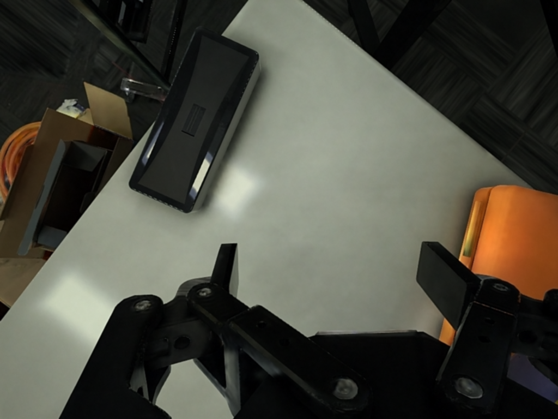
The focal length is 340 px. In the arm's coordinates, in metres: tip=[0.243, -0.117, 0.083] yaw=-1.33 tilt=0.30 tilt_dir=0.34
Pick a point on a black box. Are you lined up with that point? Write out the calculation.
Black box: at (193, 119)
Spot straight below the gripper: (307, 230)
Error right in the picture ~ -0.082 m
Error up in the picture ~ 0.080 m
Picture right, in the arm's axes = (cos(yaw), sin(yaw)) = (cos(-1.33), sin(-1.33)) = (0.238, -0.971)
Picture up, in the arm's axes = (-sin(yaw), cos(yaw)) = (0.971, 0.238)
Move = error right * picture right + error up * picture up = -0.082 * (0.238, -0.971) + 0.080 * (0.971, 0.238) = (0.058, 0.099) m
New position = tip + move = (0.243, -0.117) + (0.058, 0.099) = (0.301, -0.018) m
Distance to move = sqrt(0.058**2 + 0.099**2) = 0.115 m
Lined up (within 0.02 m)? 0.115 >= 0.02, so no
